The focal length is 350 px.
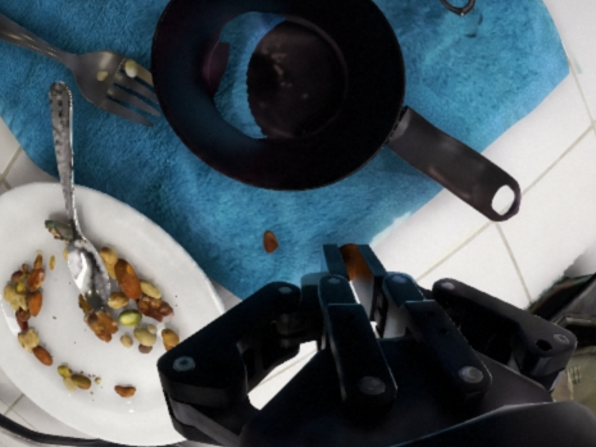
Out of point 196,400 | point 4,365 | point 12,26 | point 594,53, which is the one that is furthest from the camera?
point 4,365

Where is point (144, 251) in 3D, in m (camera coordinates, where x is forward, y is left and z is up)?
(0.170, 0.080, -0.014)

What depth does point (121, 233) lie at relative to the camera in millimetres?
166

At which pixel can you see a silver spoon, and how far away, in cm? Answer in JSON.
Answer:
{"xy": [87, 264], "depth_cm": 17.7}

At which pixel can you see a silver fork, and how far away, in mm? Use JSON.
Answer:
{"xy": [101, 58], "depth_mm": 147}

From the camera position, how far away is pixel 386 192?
183 mm

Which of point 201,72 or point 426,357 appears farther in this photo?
point 201,72

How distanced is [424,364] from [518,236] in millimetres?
165

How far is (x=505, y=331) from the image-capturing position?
10.0cm

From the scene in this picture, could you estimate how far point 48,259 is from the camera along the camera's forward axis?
18.1 centimetres

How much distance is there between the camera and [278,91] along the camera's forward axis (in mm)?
161

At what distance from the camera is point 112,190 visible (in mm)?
174

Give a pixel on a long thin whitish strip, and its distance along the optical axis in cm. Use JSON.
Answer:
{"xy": [37, 446], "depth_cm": 24.6}

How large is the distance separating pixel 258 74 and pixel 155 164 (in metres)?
0.069

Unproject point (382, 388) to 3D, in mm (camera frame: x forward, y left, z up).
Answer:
(68, -18, -36)

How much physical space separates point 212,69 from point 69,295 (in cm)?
16.4

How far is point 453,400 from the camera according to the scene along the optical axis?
0.069 metres

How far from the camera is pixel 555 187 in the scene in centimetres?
19.2

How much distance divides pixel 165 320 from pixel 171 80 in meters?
0.133
